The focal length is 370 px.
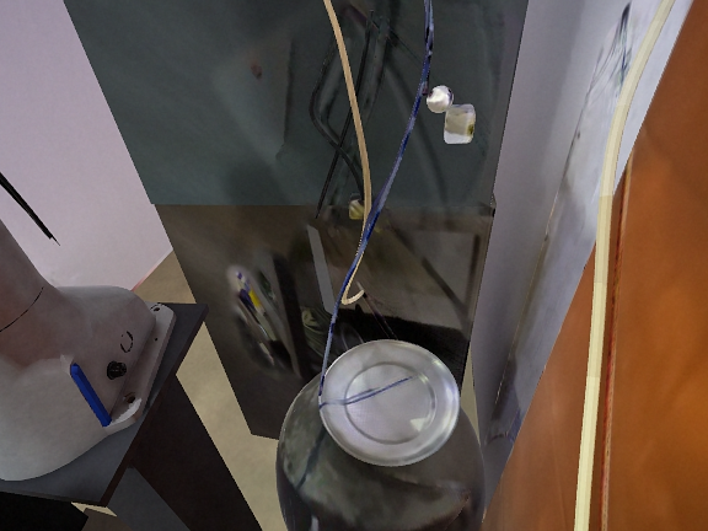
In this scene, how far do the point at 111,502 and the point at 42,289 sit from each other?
0.362 meters

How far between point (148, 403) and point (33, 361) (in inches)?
4.53

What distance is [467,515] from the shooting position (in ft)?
1.953

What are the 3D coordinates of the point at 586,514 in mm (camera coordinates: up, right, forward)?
(-136, 126, 222)

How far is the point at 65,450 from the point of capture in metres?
0.304

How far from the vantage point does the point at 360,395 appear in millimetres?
629

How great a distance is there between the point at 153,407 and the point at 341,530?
1.207 feet

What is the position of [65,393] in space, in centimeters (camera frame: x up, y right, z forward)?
(-10.9, -24.5, 28.9)

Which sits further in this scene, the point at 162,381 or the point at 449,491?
the point at 449,491

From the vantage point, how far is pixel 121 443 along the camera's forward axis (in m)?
0.322

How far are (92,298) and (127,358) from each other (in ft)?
0.240

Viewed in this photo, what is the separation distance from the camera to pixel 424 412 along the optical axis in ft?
1.979

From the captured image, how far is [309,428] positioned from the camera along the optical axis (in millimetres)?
642

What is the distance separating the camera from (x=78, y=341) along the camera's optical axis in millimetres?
305

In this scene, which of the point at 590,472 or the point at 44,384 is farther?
the point at 44,384

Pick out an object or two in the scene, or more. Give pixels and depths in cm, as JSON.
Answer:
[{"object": "silvery round disc", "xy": [363, 389], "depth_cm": 63.8}, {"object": "beige cable", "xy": [607, 162], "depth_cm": 25.0}]

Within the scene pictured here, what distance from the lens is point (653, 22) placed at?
252 mm

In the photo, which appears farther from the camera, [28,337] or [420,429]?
[420,429]
